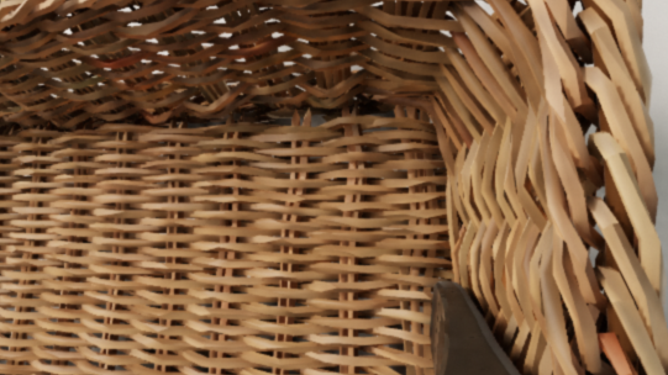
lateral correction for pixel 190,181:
left
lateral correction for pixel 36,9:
left
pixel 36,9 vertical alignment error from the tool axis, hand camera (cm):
up 8.3
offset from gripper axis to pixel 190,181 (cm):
left 10.1, then up 2.4
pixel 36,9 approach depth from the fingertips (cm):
2.0
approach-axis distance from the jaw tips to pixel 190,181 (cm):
4.2
